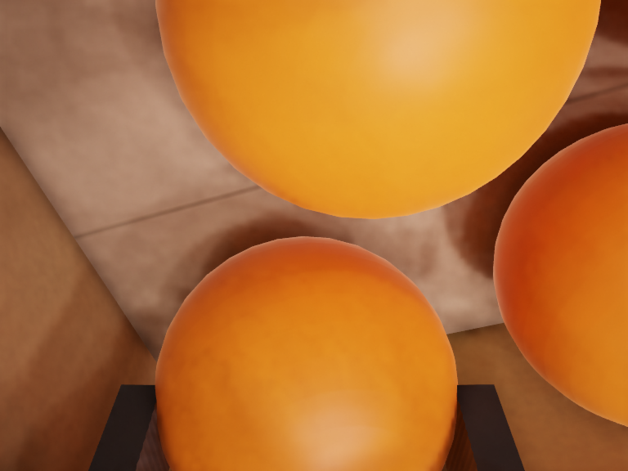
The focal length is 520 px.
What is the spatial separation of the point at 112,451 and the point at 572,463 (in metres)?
0.099

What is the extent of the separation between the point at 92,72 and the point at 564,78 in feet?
0.313

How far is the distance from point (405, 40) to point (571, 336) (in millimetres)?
65

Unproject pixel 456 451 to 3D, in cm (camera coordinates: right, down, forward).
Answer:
(2.7, 4.0, 9.7)

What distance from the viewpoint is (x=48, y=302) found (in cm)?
12.3

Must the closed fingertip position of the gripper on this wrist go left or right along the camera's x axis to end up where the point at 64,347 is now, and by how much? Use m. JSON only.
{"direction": "left", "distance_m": 0.059}

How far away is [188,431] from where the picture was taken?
8.5 cm

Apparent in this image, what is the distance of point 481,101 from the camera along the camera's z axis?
0.056 meters

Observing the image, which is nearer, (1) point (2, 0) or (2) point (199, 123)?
(2) point (199, 123)

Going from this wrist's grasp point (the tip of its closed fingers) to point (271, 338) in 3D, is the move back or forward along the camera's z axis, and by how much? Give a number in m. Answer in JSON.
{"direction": "back", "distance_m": 0.020}

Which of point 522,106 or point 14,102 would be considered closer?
point 522,106

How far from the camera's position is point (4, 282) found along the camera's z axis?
11.1 cm

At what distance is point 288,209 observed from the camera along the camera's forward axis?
0.133 meters

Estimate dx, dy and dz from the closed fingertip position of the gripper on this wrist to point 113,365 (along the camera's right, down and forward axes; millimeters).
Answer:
(-54, -1, 39)

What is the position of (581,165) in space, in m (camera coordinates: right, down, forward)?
(0.049, -0.013, 0.095)

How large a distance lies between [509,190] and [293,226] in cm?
5.5

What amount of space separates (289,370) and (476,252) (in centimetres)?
7.9

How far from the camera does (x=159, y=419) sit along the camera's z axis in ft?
0.308

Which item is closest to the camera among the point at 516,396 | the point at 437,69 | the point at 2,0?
the point at 437,69

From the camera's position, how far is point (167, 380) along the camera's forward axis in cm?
9.2

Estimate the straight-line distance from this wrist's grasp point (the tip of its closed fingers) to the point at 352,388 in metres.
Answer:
0.027

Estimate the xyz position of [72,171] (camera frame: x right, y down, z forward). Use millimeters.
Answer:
(-59, -16, 127)

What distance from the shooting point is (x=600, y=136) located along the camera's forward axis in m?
0.100

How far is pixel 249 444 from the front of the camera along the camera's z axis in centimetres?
8.0

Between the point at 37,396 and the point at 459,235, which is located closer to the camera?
the point at 37,396

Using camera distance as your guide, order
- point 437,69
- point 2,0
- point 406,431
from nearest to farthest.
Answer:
point 437,69
point 406,431
point 2,0
